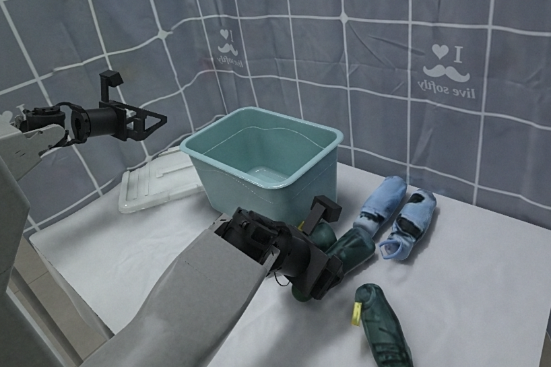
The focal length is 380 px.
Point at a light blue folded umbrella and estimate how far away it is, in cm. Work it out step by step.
Pixel: (370, 217)
Edge pixels: (369, 197), (391, 214)
Apparent size = √((391 − 369)² + (214 − 197)²) = 28 px
Actual size ≈ 5.7 cm
Depth = focal length × actual size ÷ apparent size = 380 × 5.7 ÷ 28 = 77.4 cm
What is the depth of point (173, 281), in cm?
38.2
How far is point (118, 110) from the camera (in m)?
0.779
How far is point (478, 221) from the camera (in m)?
0.764
